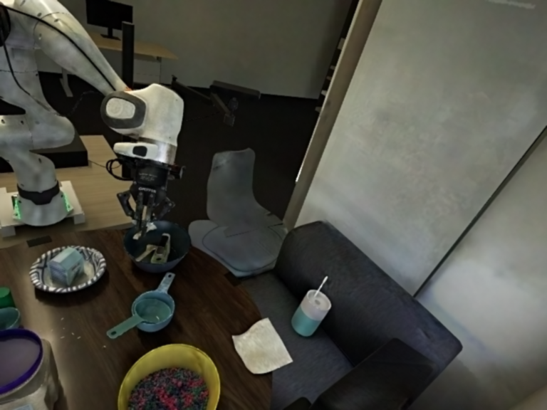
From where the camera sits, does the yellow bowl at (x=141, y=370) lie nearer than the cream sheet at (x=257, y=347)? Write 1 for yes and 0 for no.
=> 1
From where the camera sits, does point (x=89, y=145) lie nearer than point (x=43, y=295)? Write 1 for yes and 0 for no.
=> 0
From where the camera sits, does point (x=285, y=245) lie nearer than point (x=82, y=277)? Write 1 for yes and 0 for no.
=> 0
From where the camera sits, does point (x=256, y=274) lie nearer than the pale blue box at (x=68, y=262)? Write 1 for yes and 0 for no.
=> 0
